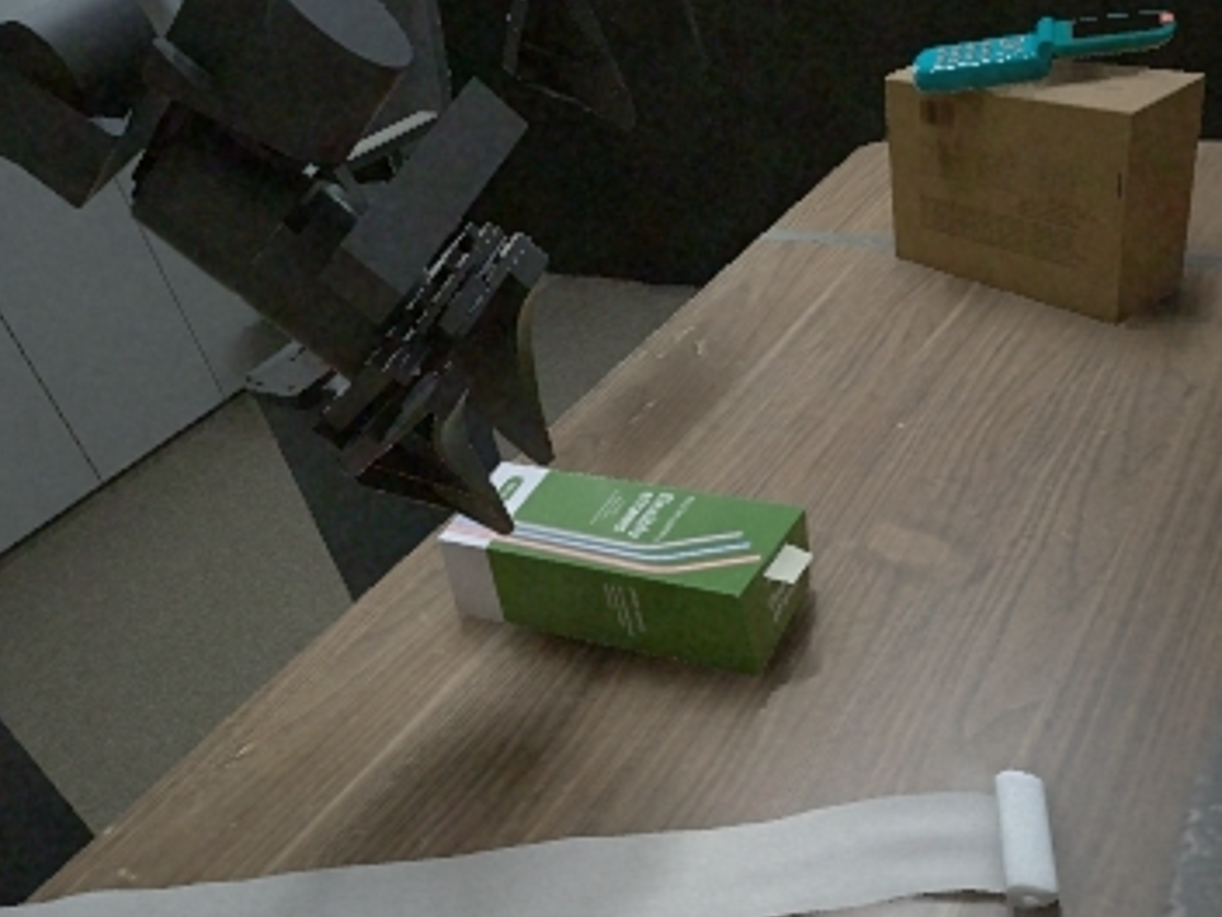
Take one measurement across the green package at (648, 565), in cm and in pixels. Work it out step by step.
Real span ≈ 19.6 cm
Opposite edges: (448, 525), (801, 596)
Apparent span = √((801 - 448)² + (596 - 525)²) = 360 px
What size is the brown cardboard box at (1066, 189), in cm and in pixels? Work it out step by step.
Real span ≈ 21.0 cm
Opposite edges: (889, 171), (1190, 203)
Apparent span = √((1190 - 889)² + (203 - 171)²) = 303 px
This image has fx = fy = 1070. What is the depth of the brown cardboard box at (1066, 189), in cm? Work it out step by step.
Distance = focal length · real span / apparent span = 1070 · 21.0 / 303 = 74.2 cm
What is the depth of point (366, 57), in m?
0.366
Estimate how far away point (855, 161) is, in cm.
103.8
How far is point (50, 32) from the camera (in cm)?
36.7
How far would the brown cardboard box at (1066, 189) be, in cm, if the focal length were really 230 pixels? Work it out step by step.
Distance = focal length · real span / apparent span = 230 · 21.0 / 303 = 15.9 cm
